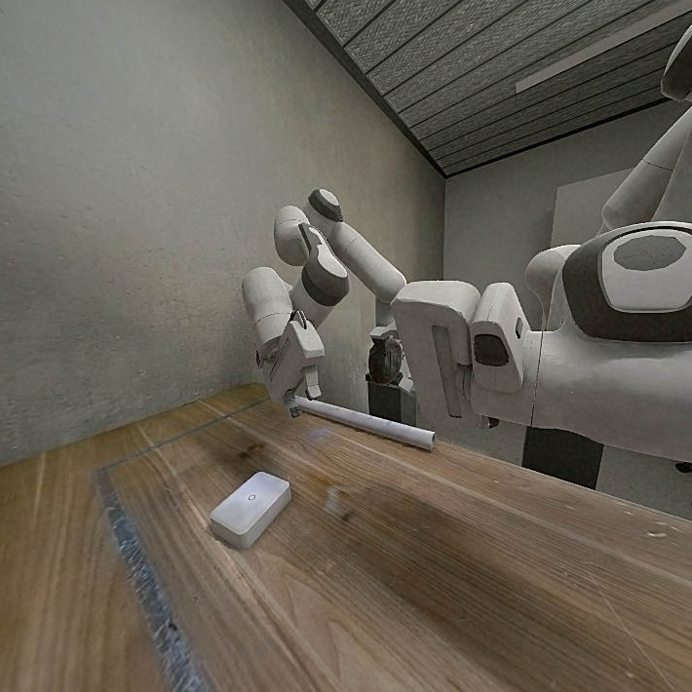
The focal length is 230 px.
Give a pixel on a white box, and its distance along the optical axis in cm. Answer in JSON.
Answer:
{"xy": [245, 513], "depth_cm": 33.6}

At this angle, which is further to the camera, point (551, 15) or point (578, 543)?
point (551, 15)

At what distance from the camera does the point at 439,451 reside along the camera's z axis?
47.6 centimetres

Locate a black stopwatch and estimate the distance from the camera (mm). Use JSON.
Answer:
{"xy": [382, 355], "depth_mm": 288}

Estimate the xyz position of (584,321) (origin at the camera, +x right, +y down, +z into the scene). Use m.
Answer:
(0.181, -0.019, 0.174)

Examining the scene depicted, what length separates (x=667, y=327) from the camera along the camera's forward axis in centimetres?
14.6

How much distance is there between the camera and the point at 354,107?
4.509 feet

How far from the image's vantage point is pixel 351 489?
0.397 meters

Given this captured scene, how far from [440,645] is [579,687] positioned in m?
0.107

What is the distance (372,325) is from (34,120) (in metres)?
1.497

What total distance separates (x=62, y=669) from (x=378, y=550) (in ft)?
1.058

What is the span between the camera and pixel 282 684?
0.647 feet

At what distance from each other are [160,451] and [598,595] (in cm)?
77.1

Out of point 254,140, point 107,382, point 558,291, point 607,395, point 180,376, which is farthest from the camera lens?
point 254,140

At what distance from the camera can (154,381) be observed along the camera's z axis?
74.1cm

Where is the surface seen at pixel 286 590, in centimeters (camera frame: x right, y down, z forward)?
(-6.9, 28.2, 26.4)

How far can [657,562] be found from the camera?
0.260 meters

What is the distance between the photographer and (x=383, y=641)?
217mm

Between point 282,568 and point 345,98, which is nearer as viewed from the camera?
point 282,568
